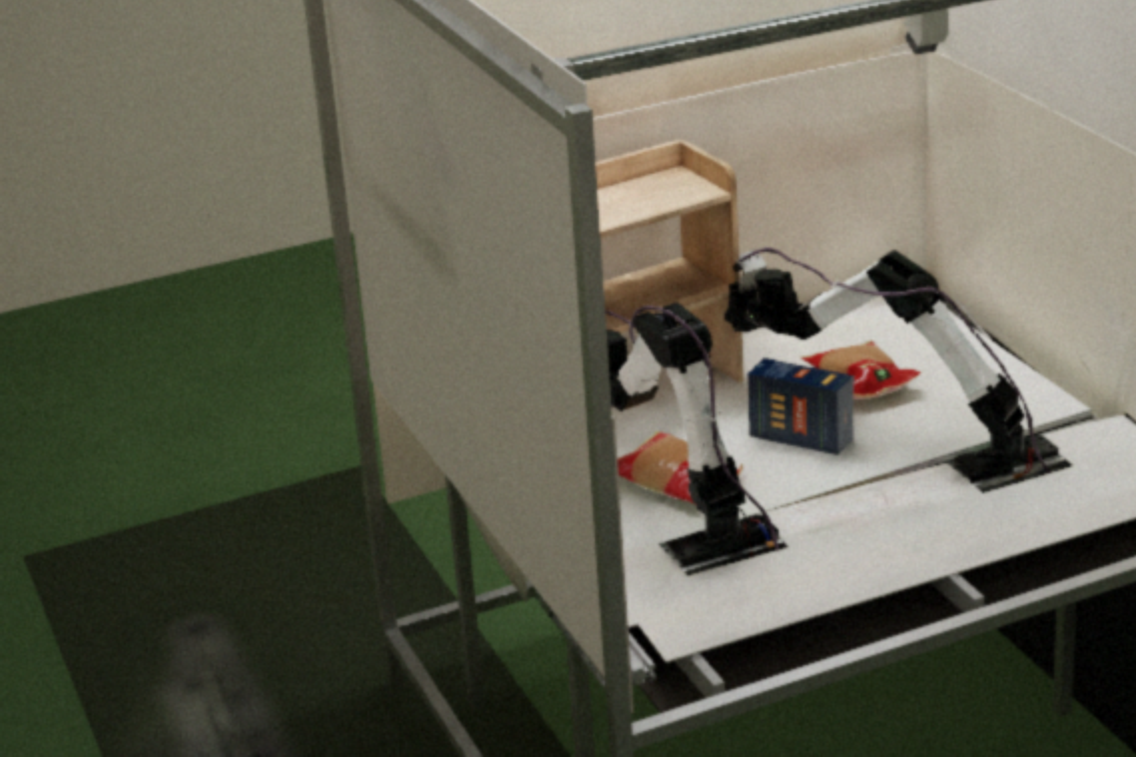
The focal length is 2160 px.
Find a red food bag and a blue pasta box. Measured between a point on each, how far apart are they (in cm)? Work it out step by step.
Red food bag: pixel (869, 368), depth ≈ 439.6 cm
Blue pasta box: pixel (821, 418), depth ≈ 420.7 cm
Gap across the image ≈ 14.4 cm
Depth gap = 439.6 - 420.7 = 18.9 cm
Distance = √(gap across the image² + depth gap²) = √(14.4² + 18.9²) = 23.8 cm
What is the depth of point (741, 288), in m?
4.365
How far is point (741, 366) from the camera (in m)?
4.506
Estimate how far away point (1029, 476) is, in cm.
415.9
